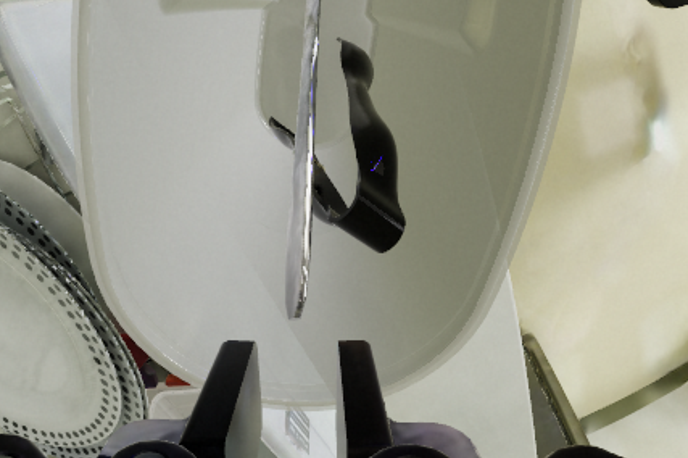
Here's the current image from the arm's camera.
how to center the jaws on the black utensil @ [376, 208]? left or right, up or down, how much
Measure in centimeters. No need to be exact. 2 centimeters right, 3 centimeters up
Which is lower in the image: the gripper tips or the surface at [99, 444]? the surface at [99, 444]
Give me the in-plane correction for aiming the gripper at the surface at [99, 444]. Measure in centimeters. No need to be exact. 20 centimeters left, 22 centimeters down
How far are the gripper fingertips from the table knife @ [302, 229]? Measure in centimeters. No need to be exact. approx. 7 centimeters
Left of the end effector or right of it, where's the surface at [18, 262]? left
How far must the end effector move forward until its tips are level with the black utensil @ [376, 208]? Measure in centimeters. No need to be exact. approx. 6 centimeters
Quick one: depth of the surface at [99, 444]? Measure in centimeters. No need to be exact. approx. 33 centimeters
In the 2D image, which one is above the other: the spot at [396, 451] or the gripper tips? the gripper tips
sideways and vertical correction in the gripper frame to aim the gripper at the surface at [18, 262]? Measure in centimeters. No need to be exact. 20 centimeters left, 3 centimeters down
